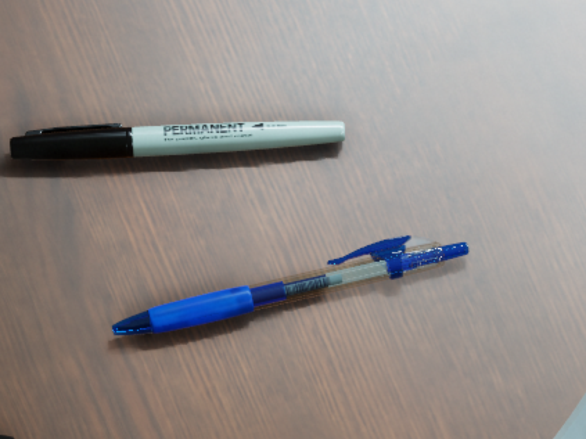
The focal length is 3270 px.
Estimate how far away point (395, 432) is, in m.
1.295
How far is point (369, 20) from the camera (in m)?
1.374
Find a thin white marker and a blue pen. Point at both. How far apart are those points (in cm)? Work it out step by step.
Thin white marker: pixel (190, 140), depth ≈ 133.3 cm
Blue pen: pixel (166, 316), depth ≈ 130.0 cm
Offset across the image ≈ 7.2 cm
Depth offset = 133.3 - 130.0 = 3.3 cm
Straight-line distance = √(offset across the image² + depth offset²) = √(7.2² + 3.3²) = 7.9 cm
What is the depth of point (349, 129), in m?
1.351
